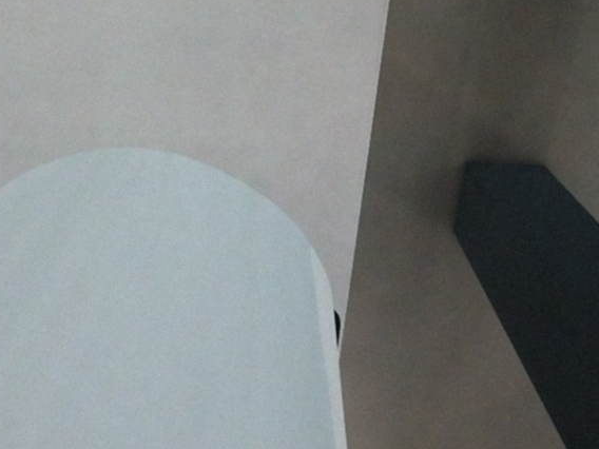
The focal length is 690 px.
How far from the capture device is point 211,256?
0.405 ft

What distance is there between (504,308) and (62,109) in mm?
794

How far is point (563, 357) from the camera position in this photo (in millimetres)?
849

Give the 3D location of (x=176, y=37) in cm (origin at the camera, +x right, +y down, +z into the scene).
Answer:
(-7.3, -11.1, 41.3)

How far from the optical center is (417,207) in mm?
1314

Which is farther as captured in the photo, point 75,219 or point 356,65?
point 356,65

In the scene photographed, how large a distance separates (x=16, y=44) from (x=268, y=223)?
12.68 inches

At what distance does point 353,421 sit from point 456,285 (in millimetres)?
399

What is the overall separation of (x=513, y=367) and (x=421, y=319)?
0.789 feet

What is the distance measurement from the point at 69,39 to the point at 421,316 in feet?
3.687

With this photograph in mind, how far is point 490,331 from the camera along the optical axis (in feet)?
4.747

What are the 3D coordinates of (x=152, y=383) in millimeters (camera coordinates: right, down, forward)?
(-19, 20, 86)

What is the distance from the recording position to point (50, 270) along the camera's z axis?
10.4 cm

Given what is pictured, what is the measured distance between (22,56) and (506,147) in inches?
39.72

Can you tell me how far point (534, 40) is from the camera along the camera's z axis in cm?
118.7

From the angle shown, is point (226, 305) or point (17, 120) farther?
point (17, 120)

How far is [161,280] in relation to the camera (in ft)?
0.357

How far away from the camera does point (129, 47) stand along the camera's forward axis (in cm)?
41.5

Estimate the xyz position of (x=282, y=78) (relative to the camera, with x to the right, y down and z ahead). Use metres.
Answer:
(-0.011, -0.089, 0.427)

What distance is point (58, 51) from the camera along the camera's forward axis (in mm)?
413

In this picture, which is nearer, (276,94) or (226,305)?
(226,305)
